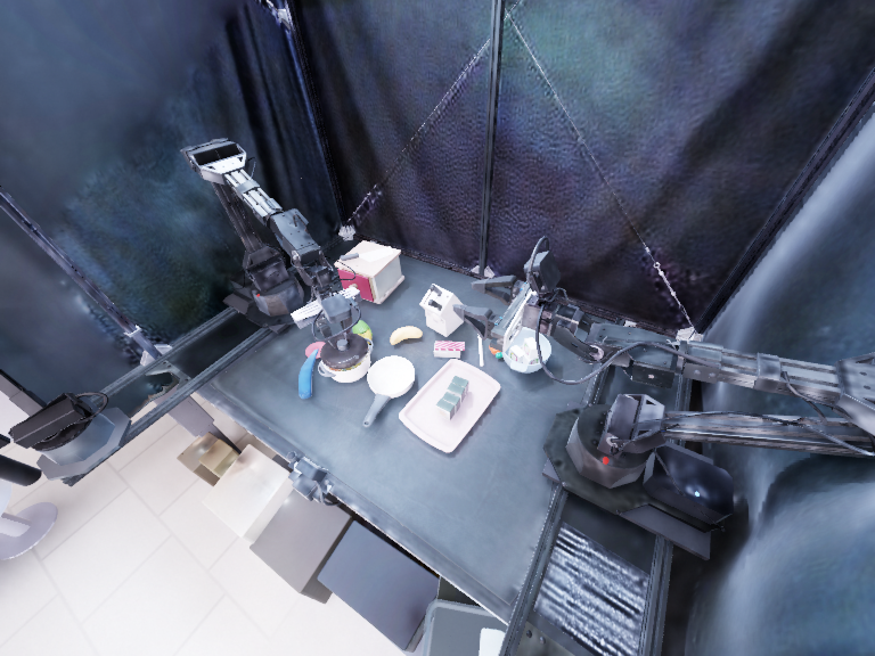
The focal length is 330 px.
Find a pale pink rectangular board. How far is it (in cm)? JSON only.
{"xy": [438, 427], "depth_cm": 73.2}
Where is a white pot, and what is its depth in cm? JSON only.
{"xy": [338, 377], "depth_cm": 80.7}
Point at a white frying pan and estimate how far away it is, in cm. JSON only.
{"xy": [393, 370], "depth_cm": 84.8}
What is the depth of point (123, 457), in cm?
152.7
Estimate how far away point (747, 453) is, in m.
0.57
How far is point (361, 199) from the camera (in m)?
1.20
